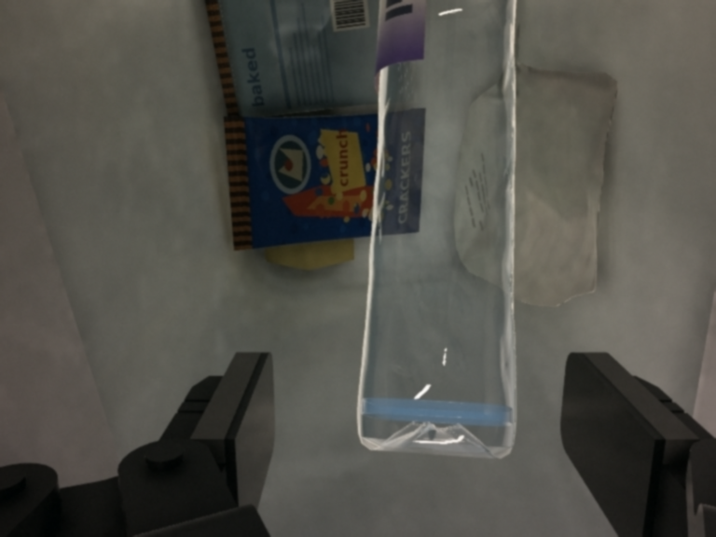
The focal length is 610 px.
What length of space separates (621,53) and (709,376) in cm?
11.0

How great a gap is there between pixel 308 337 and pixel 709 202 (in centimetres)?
20.7

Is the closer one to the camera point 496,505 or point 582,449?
point 582,449

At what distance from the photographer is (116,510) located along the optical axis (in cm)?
8.0

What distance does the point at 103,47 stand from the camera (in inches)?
7.66

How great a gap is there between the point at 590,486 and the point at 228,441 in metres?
0.07

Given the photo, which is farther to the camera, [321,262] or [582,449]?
[321,262]

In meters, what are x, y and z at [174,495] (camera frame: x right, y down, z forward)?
(-0.022, 0.028, 0.075)

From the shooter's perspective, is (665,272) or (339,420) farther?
(339,420)

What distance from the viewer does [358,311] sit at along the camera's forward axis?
340 mm

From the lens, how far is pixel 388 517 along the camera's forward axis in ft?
0.71

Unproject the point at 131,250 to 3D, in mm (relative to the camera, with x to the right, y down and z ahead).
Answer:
(-75, -6, 205)

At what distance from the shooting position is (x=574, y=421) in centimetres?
12.2

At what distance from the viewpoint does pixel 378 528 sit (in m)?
0.21

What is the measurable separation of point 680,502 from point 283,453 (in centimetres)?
18.4

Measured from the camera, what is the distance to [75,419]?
143mm

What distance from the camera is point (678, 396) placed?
0.19 meters
